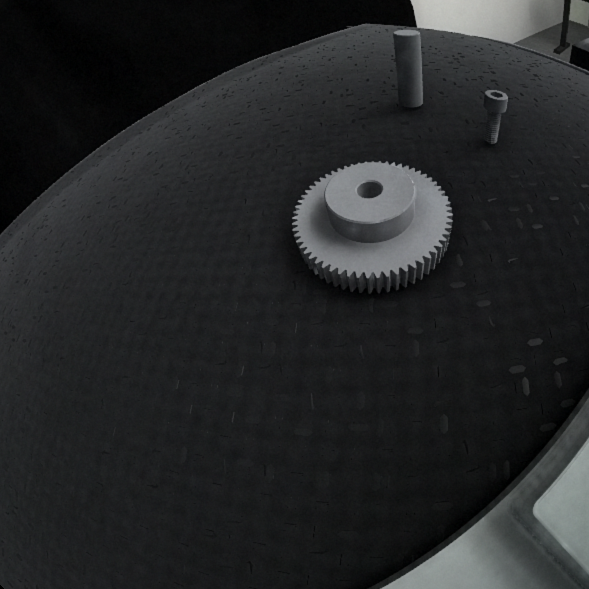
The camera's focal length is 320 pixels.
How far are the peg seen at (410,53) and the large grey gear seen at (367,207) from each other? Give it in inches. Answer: 5 inches
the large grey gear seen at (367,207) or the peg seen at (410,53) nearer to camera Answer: the large grey gear
